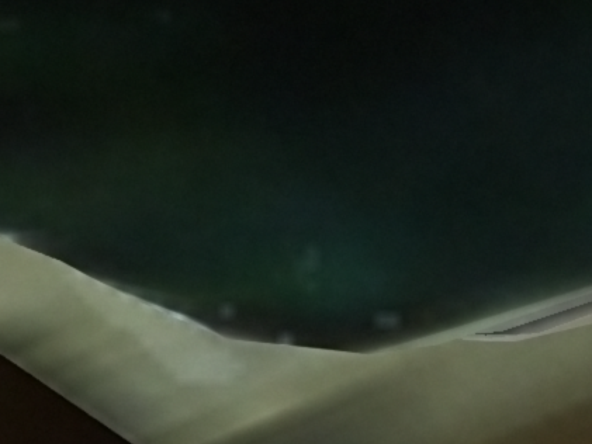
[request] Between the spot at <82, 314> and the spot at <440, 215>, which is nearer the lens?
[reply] spot at <440, 215>
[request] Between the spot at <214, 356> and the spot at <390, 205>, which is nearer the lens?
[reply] spot at <390, 205>
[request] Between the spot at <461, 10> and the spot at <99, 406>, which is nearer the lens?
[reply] spot at <461, 10>
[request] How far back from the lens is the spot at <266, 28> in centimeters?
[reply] 51.9
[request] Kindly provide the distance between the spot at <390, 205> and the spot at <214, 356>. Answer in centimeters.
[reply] 61.6
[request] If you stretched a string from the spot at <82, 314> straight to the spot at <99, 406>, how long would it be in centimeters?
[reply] 4.4
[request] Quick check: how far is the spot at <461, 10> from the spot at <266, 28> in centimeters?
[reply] 2.0
